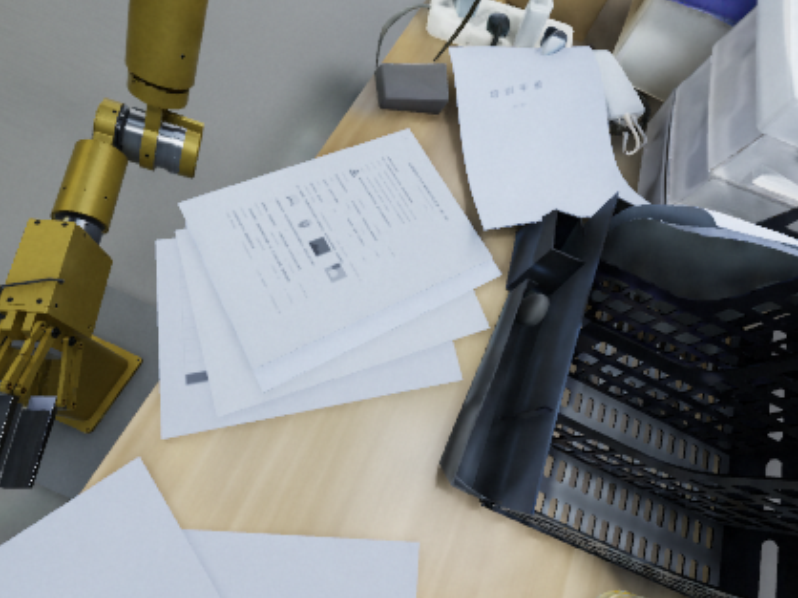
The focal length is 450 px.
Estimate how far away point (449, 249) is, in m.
0.53
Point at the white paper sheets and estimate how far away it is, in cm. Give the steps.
Location: (291, 235)
Edge pixels: (216, 286), (442, 181)
Apparent size = sqrt((442 - 216)^2 + (286 - 181)^2) = 249 px
Actual size: about 29.5 cm
Distance from the camera = focal length * actual size / apparent size = 450 * 29.5 / 249 = 53.3 cm
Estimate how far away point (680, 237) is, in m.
0.43
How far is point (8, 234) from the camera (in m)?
1.17
